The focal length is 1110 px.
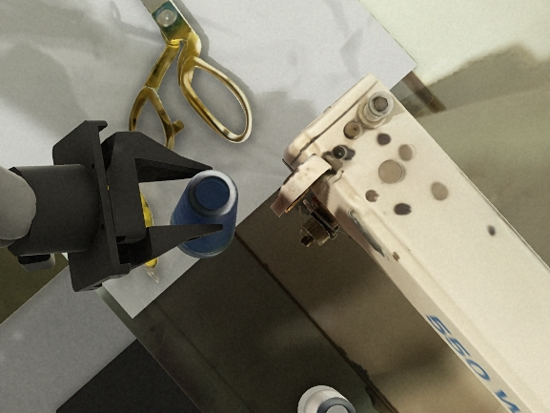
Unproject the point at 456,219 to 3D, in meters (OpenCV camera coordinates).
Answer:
(0.119, 0.009, 0.733)

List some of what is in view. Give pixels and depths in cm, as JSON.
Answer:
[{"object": "cream sewing machine", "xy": [454, 320], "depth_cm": 73.6}]

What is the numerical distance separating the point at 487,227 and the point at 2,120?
0.436 m

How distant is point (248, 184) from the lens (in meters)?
0.947

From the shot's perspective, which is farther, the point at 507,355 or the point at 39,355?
the point at 39,355

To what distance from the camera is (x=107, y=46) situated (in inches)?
37.59

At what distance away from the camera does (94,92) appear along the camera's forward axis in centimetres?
95.0

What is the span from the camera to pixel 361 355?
36.98 inches

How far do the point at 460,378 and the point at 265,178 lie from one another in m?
0.236

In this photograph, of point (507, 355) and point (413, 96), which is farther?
point (413, 96)

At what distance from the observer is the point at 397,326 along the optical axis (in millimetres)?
943

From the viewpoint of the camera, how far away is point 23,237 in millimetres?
689

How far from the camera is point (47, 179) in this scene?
0.690 m

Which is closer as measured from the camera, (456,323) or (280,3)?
(456,323)

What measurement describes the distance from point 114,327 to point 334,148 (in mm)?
798

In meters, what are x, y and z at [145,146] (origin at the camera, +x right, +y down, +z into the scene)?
(-0.085, -0.039, 0.725)

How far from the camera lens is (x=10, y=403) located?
1.444m

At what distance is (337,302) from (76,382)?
2.017ft
